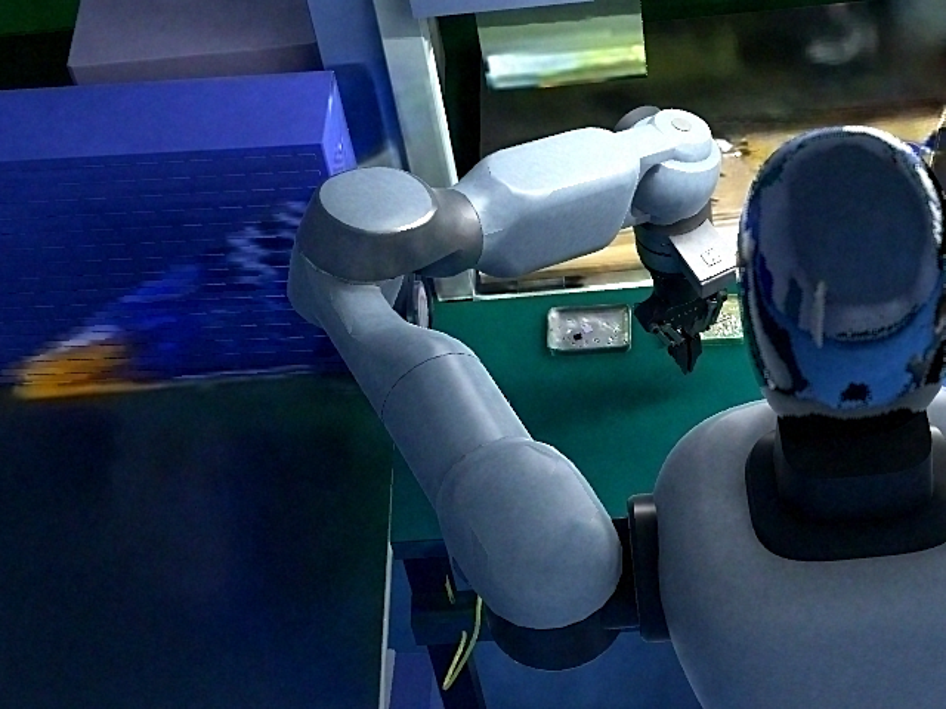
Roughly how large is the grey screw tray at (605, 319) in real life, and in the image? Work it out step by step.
True span ≈ 9.0 cm
Opposite edges: (547, 332), (630, 327)
Span in the image = sqrt((630 - 547)^2 + (332 - 327)^2) = 83 px
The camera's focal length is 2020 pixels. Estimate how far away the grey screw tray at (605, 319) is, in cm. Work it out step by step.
Depth = focal length * true span / span in the image = 2020 * 9.0 / 83 = 219.0 cm
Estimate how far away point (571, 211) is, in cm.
171.9
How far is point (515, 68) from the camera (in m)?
1.974
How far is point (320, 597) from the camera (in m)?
1.997
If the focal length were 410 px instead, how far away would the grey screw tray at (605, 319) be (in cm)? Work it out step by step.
Depth = focal length * true span / span in the image = 410 * 9.0 / 83 = 44.5 cm
